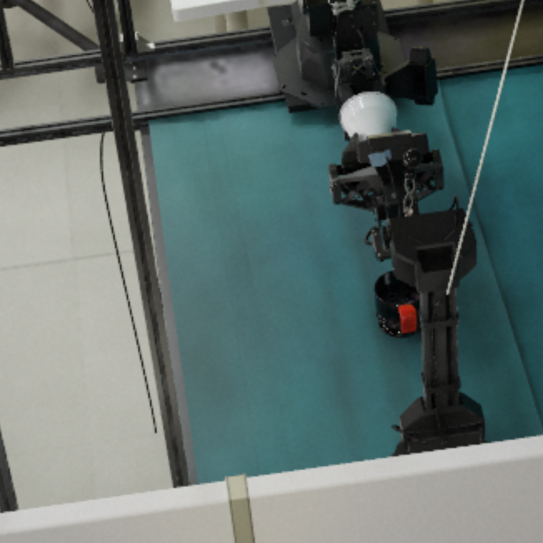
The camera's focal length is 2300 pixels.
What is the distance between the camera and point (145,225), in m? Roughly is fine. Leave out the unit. 2.4
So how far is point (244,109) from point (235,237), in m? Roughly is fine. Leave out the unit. 0.3
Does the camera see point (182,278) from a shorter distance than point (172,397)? No.
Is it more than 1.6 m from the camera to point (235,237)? Yes.
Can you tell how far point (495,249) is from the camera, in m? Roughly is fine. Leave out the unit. 3.3
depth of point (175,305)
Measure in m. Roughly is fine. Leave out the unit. 3.3
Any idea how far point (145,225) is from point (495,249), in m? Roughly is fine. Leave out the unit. 1.1
